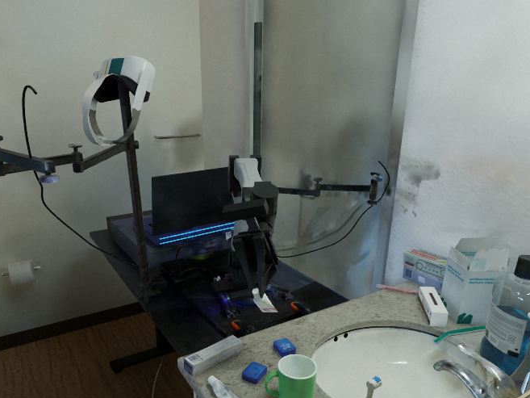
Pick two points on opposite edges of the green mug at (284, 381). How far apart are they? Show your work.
Physical size: about 9.8 cm
Opposite edges: (264, 379), (315, 386)
Apparent size = sqrt((315 - 264)^2 + (386 - 379)^2) = 51 px
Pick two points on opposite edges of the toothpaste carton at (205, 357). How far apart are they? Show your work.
Physical size: about 15.0 cm
Opposite edges: (183, 369), (241, 340)
Apparent size = sqrt((241 - 183)^2 + (369 - 340)^2) = 65 px
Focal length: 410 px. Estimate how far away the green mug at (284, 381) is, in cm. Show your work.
Depth = focal length * physical size / apparent size = 410 * 9.8 / 51 = 78.8 cm
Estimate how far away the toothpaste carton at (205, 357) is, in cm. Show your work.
Depth = focal length * physical size / apparent size = 410 * 15.0 / 65 = 94.6 cm
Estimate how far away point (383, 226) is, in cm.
150.7
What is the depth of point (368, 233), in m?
1.662
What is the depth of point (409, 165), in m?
1.378
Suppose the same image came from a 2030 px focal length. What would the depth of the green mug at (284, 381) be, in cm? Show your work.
Depth = focal length * physical size / apparent size = 2030 * 9.8 / 51 = 390.1 cm
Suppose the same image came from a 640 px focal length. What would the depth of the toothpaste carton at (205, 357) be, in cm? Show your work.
Depth = focal length * physical size / apparent size = 640 * 15.0 / 65 = 147.7 cm
